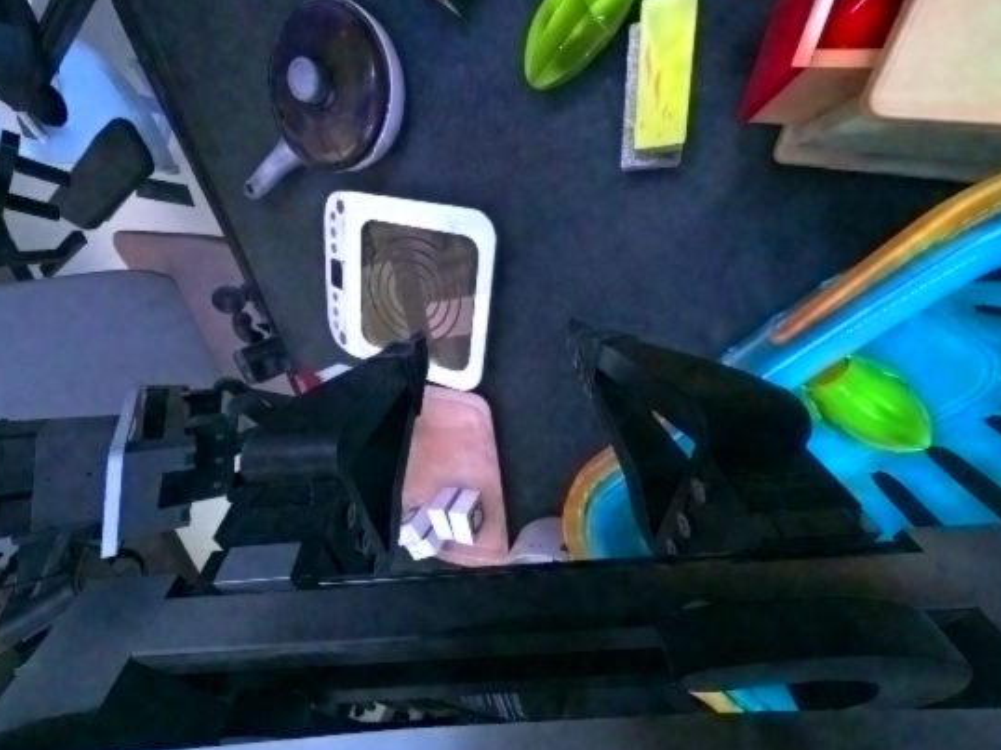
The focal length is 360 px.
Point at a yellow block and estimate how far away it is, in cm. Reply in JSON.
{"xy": [657, 101], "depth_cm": 20.7}
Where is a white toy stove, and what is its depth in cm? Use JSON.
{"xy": [413, 281], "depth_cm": 30.7}
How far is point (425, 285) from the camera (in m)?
0.304
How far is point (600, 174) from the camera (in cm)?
25.9
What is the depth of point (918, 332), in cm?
21.6
